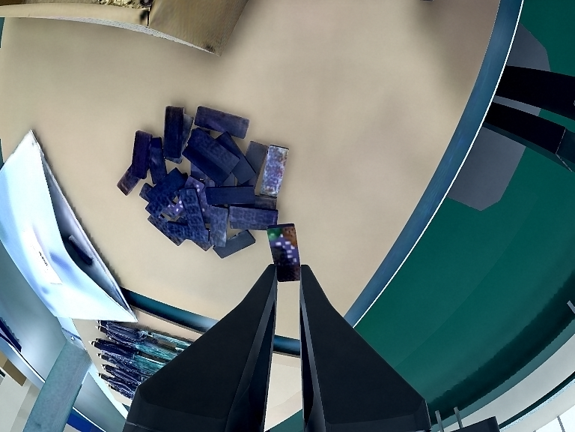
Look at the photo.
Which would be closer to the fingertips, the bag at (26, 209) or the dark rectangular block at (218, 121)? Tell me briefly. My pick is the dark rectangular block.
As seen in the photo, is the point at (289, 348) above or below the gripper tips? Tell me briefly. In the photo, the point at (289, 348) is below the gripper tips.
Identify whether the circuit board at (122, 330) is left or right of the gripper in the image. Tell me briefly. I'd say left.
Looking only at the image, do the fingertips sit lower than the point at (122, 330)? Nope.
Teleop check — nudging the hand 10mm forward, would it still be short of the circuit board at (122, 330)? Yep
